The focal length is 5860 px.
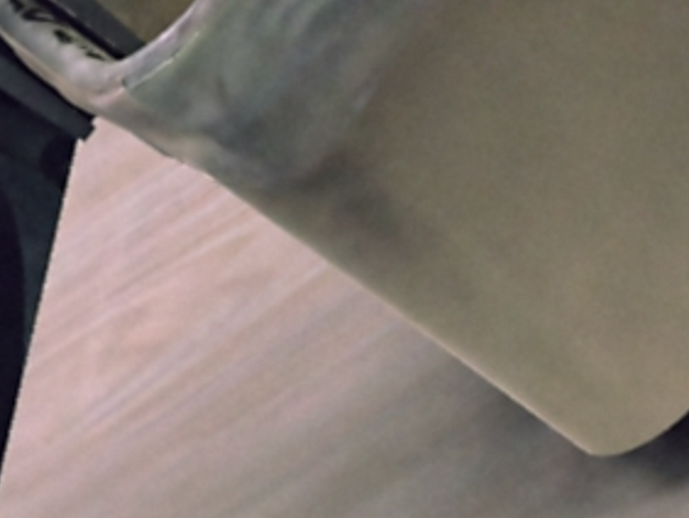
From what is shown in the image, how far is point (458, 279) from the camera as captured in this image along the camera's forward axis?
3.981 ft

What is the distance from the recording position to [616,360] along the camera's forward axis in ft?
4.03

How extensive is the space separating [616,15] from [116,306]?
348 millimetres

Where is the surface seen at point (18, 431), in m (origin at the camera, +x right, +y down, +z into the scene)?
(-0.085, 0.045, 1.523)

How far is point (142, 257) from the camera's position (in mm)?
1529

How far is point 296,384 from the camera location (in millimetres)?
1421

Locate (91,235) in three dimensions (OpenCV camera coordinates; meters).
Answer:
(-0.067, -0.006, 1.562)

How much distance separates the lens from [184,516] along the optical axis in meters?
1.42

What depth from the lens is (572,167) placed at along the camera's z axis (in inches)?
47.59

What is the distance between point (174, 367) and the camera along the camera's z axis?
58.14 inches

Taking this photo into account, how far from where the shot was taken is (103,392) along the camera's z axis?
4.918 ft

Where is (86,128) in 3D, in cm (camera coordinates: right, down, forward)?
(-5.5, -2.8, 124.8)

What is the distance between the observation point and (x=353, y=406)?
4.568 ft
